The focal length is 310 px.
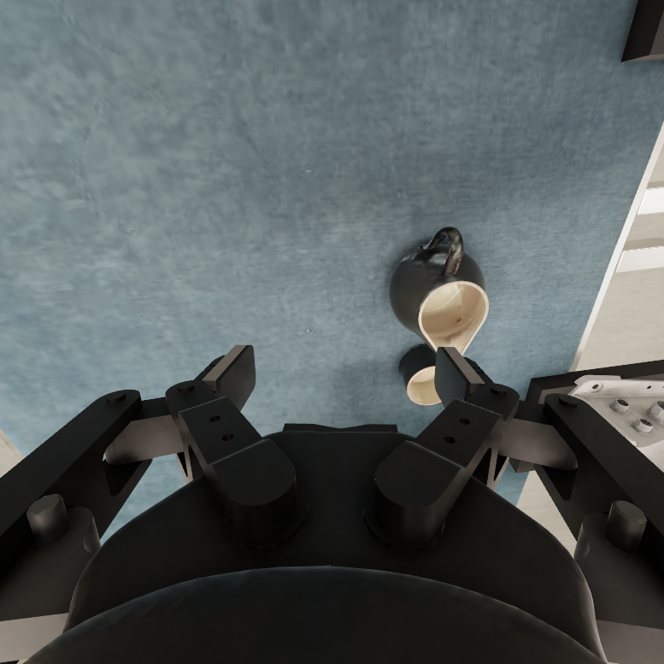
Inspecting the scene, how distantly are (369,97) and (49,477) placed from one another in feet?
0.912

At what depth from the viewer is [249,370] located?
14.4 centimetres

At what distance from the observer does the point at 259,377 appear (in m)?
0.371

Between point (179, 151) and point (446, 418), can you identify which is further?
point (179, 151)

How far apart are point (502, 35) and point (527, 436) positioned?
11.24 inches

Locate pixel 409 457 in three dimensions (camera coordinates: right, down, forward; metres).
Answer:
(0.016, 0.024, 0.062)

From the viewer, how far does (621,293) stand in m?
1.201

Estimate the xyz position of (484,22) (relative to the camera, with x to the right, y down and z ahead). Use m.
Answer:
(0.112, -0.226, 0.204)

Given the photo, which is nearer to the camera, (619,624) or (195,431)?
(619,624)

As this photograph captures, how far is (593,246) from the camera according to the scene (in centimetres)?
30.2

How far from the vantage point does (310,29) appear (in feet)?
0.670

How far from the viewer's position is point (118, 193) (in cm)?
25.8

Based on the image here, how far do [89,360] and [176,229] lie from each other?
180mm

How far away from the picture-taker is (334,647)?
21 mm

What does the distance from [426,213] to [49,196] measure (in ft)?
1.034

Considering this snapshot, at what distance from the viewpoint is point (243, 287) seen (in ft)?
1.011

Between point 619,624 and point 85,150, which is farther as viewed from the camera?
point 85,150
